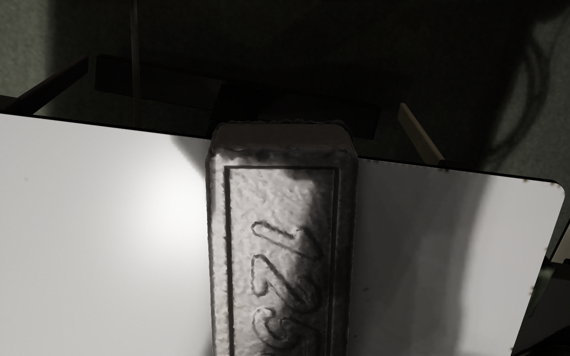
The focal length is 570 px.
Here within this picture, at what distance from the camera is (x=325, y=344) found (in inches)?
8.15

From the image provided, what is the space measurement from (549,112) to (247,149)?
1.24 metres

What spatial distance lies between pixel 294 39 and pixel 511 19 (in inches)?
17.80

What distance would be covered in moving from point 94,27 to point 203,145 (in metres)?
1.07

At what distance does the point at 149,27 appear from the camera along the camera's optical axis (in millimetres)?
1167

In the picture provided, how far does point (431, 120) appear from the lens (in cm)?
126.2

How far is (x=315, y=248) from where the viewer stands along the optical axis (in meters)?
0.19

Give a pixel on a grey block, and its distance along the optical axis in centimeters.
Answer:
(272, 279), 19.6 centimeters

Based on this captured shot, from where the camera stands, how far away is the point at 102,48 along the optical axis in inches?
46.56

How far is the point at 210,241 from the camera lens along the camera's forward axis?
190mm

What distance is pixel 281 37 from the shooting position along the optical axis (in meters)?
1.18

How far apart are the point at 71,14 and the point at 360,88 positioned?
0.62 meters

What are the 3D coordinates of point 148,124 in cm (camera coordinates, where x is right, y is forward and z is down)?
(-30.2, 125.4, -11.8)

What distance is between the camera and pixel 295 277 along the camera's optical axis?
19.7cm

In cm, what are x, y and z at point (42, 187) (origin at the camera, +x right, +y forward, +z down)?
(-9.1, 21.3, 0.4)

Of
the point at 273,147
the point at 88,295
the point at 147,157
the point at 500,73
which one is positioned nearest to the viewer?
the point at 273,147

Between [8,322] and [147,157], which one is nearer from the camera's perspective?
[147,157]

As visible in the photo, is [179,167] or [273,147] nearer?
[273,147]
